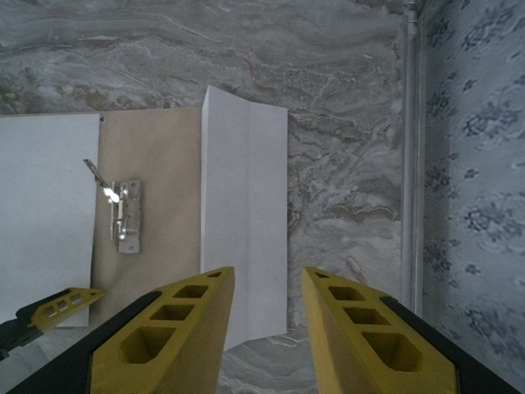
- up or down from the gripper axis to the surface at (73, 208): Down
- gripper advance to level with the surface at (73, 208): 14 cm
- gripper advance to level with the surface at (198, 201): 14 cm
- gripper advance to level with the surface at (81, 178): 16 cm
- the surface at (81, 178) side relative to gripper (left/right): Left
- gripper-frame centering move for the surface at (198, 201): 10 cm left and 2 cm down
